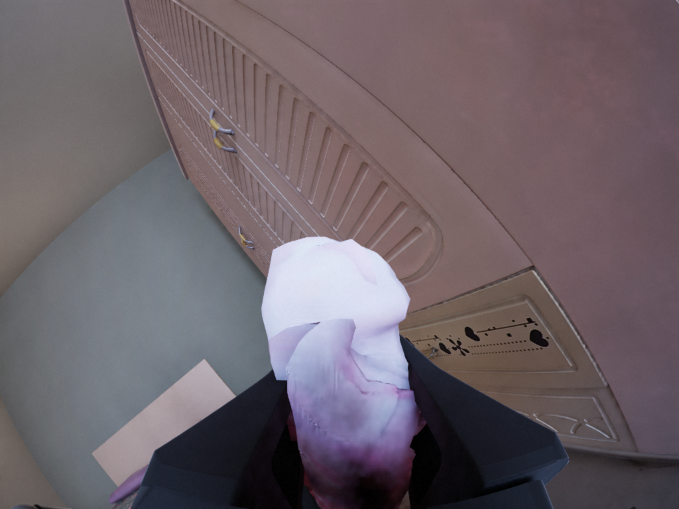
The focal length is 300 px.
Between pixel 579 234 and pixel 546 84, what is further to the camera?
pixel 579 234

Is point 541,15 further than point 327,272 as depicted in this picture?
Yes

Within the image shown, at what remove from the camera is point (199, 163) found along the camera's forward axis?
1273 millimetres

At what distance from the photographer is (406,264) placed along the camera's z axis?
467 mm

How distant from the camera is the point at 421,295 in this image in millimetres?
491

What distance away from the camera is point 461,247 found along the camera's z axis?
0.34 meters

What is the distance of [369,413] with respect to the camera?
0.209 ft

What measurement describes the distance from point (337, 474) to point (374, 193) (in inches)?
15.03

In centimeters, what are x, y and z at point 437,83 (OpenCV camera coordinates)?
(8.7, -15.2, 22.7)

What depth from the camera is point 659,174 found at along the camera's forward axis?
0.387 feet

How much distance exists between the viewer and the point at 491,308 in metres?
0.37

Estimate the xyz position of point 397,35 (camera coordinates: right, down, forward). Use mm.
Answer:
(52, -198, 219)

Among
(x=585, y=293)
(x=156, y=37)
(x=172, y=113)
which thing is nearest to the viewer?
(x=585, y=293)

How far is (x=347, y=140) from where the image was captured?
0.38 meters

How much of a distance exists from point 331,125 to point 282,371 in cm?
37.6

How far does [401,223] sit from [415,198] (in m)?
0.06

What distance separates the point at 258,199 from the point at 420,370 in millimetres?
853
